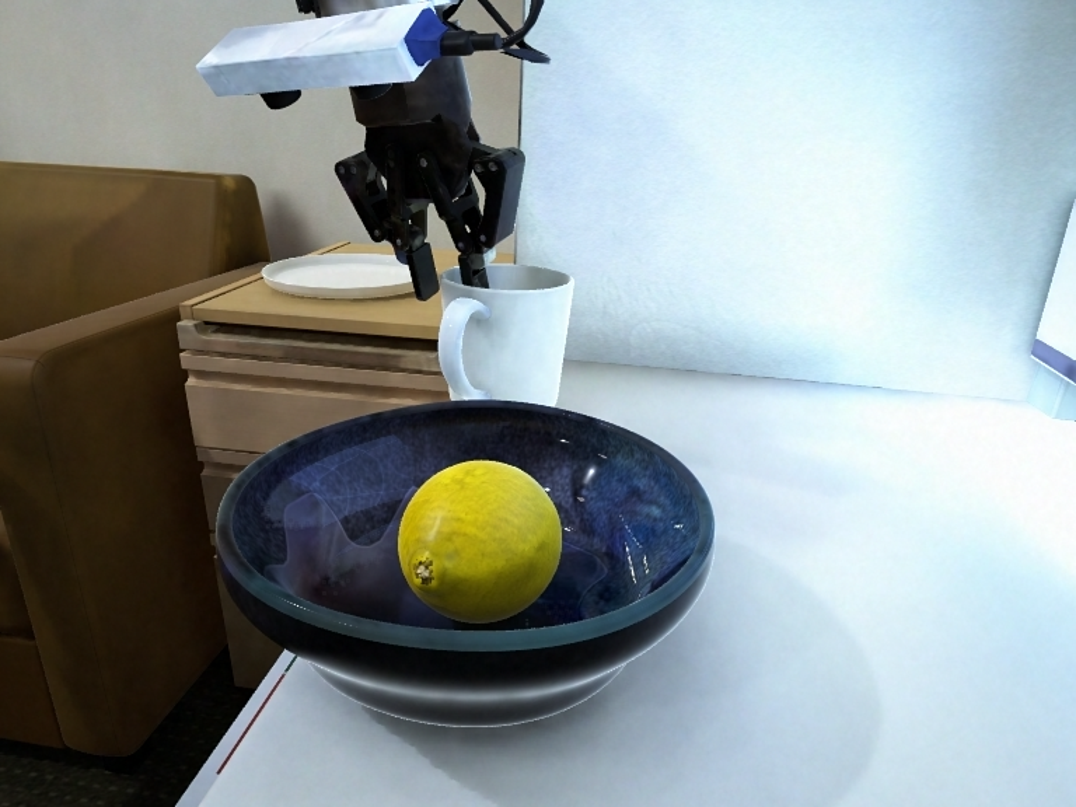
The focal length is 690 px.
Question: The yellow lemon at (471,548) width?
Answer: 6.3 centimeters

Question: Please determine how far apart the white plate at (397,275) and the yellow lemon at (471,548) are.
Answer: 93.2 centimeters

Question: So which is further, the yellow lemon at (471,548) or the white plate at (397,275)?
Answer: The white plate

